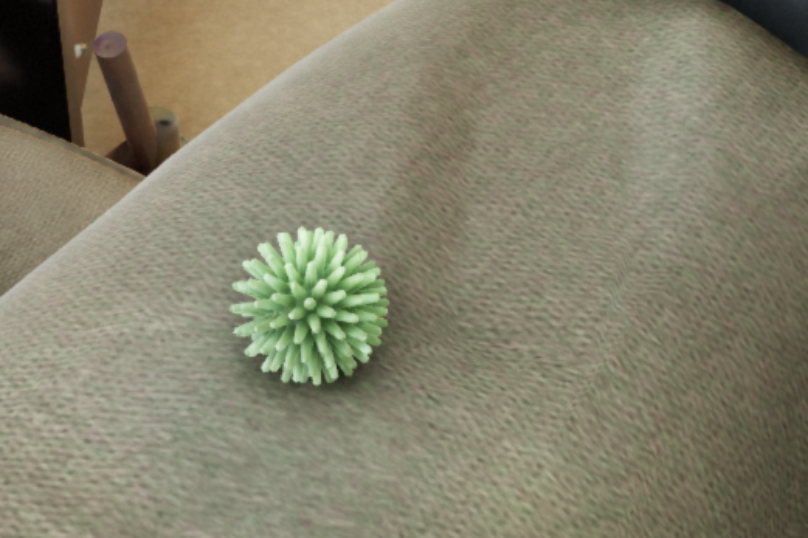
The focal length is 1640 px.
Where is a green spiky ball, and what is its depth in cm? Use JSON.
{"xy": [309, 296], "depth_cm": 41.0}
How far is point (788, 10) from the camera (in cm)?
53.8
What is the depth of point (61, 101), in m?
1.20
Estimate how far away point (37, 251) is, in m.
0.81
